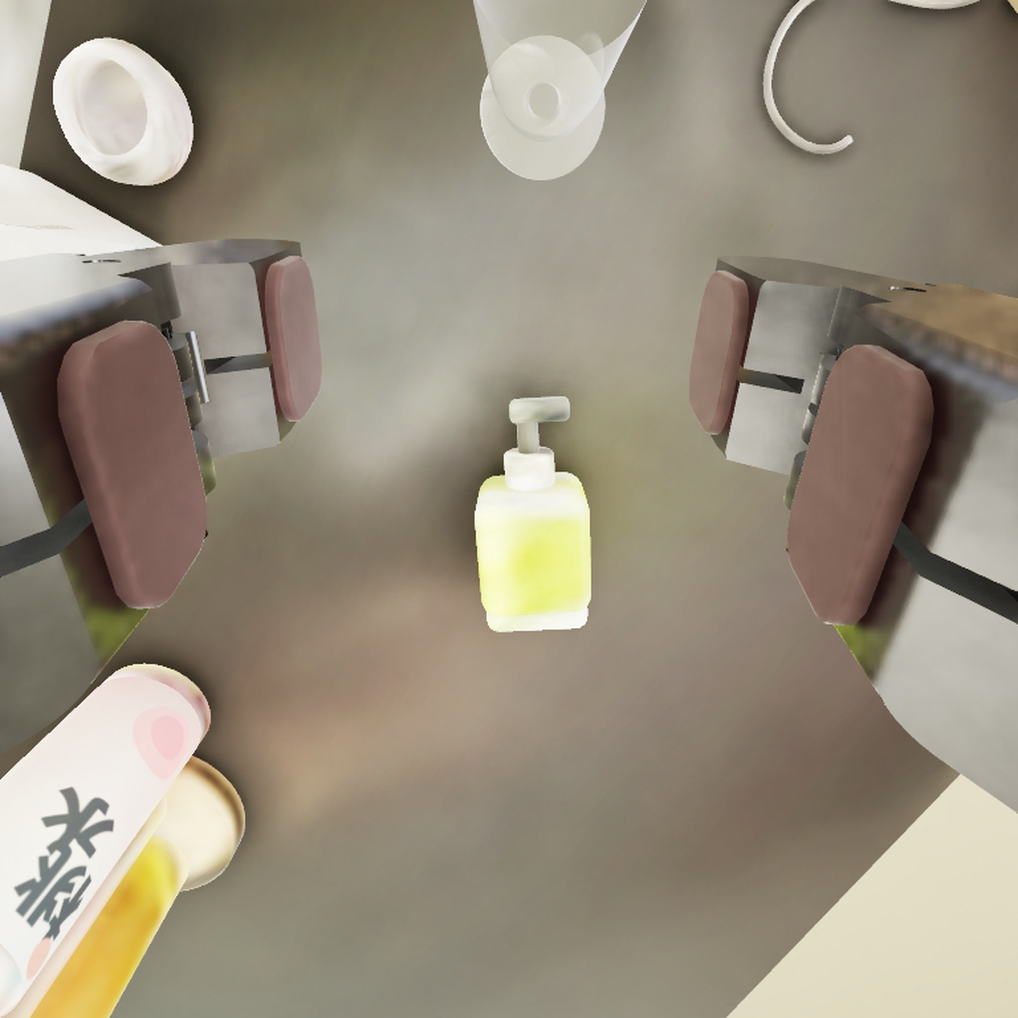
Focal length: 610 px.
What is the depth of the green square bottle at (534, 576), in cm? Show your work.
Real size ≈ 6.9 cm
Edge pixels: (530, 489), (537, 629)
Size in the image = sqrt((537 - 530)^2 + (629 - 489)^2) = 140 px
Distance from the camera = focal length * real size / size in the image = 610 * 6.9 / 140 = 30.1 cm
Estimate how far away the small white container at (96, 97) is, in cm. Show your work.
Real size ≈ 5.1 cm
Edge pixels: (79, 156), (166, 70)
Size in the image = sqrt((166 - 79)^2 + (156 - 70)^2) = 122 px
Distance from the camera = focal length * real size / size in the image = 610 * 5.1 / 122 = 25.5 cm
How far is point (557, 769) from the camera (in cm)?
39.2
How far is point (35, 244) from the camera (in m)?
0.20
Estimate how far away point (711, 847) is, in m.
0.41
